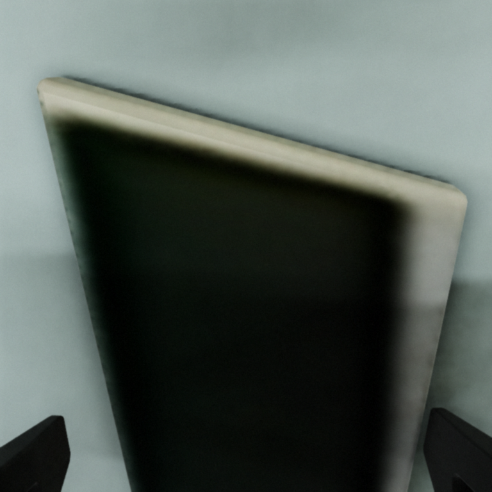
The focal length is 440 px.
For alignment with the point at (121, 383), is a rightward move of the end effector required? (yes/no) no
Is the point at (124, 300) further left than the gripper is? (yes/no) yes
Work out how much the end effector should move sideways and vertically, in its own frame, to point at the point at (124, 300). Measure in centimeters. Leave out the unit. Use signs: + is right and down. [-2.8, -3.4]
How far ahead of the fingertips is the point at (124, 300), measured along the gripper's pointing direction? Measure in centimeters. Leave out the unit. 0.5
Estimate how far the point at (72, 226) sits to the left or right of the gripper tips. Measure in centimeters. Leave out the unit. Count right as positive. -3.8
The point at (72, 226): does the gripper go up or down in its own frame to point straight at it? up
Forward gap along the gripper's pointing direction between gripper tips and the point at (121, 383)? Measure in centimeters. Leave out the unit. 0.6
